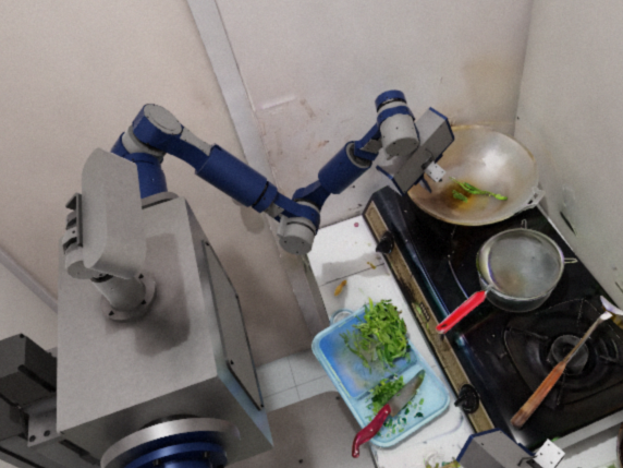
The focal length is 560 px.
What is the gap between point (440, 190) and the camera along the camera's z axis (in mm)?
1329

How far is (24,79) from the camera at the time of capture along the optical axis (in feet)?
3.522

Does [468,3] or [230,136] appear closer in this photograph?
[468,3]

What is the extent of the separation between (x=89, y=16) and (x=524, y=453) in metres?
1.016

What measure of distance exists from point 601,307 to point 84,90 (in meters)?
1.129

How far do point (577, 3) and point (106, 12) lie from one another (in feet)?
2.836

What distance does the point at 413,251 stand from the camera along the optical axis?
1.275 metres

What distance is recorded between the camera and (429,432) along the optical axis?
1143 mm

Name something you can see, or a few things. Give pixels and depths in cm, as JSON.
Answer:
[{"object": "spatula", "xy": [619, 315], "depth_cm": 107.5}, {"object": "red handled strainer", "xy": [522, 252], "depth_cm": 115.0}, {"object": "light blue cutting board tray", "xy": [427, 396], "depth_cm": 118.3}]

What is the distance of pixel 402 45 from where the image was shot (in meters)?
1.144

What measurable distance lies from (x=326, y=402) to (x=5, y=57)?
1201 mm

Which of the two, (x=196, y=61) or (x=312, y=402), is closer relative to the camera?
(x=196, y=61)

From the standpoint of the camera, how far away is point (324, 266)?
56.66 inches

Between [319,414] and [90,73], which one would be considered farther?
[319,414]

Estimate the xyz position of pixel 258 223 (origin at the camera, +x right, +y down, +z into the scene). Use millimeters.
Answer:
(-146, -30, 1557)

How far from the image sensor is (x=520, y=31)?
1199 millimetres

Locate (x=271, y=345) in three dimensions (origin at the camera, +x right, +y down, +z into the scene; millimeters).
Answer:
(-147, 416, 2085)

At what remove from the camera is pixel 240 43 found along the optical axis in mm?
1046
